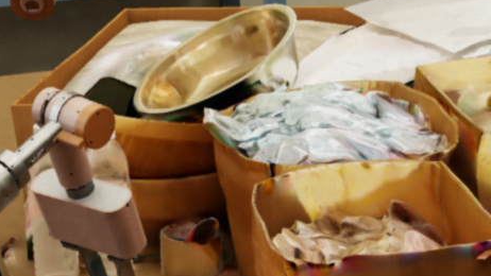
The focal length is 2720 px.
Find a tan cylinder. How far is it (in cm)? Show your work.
Location: (204, 265)
Opposite edges: (160, 253), (222, 253)
Apparent span = 222 - 160 = 62 px
Actual span ≈ 8.4 cm
Distance from the camera = focal length × actual span / apparent span = 2720 × 8.4 / 62 = 368.5 cm
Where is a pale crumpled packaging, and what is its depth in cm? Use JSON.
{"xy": [281, 100], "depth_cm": 353.2}
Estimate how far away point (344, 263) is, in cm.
307.4
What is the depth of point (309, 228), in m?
3.360
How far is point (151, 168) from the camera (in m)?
3.734
